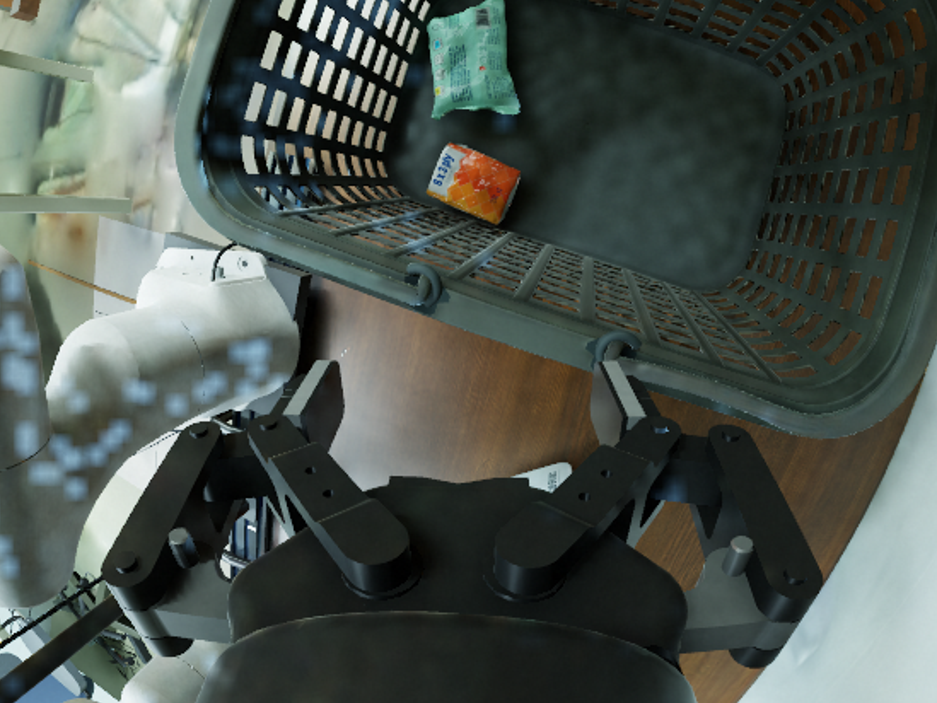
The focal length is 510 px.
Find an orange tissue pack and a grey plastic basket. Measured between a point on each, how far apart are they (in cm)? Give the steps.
Orange tissue pack: at (451, 181), depth ≈ 45.7 cm
Grey plastic basket: at (683, 113), depth ≈ 43.5 cm
Difference in the image plane ≈ 22.6 cm
Depth difference = 45.7 - 43.5 = 2.2 cm
Straight-line distance = sqrt(difference in the image plane^2 + depth difference^2) = sqrt(22.6^2 + 2.2^2) = 22.7 cm
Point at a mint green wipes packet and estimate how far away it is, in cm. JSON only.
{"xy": [461, 79], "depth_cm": 43.6}
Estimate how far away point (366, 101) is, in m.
0.516
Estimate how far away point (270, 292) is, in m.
0.501
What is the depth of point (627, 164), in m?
0.451
